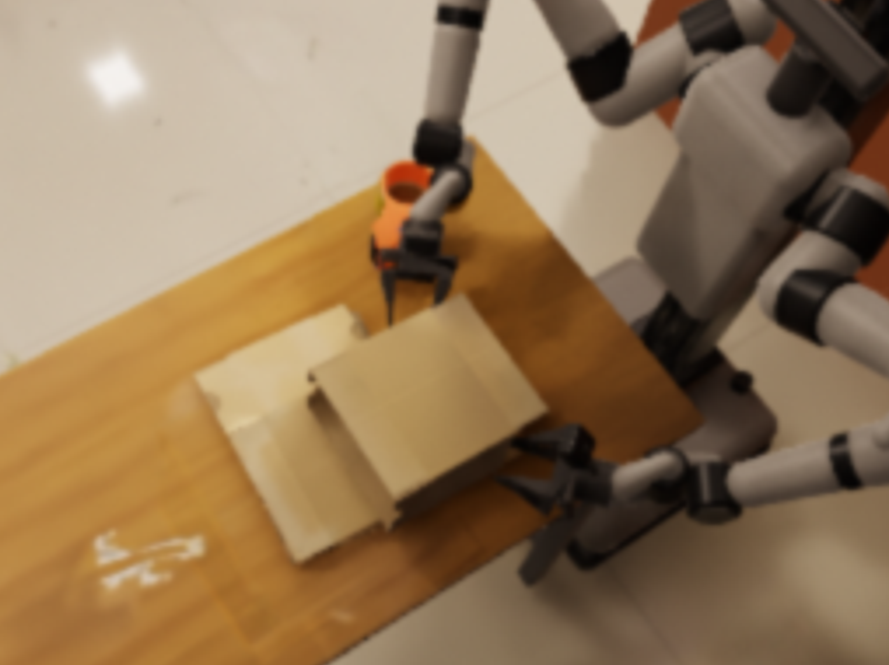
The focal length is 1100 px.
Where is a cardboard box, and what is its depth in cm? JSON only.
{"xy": [446, 421], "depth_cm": 133.9}
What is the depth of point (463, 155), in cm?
145.2
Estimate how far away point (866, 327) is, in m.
1.23
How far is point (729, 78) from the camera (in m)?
1.33
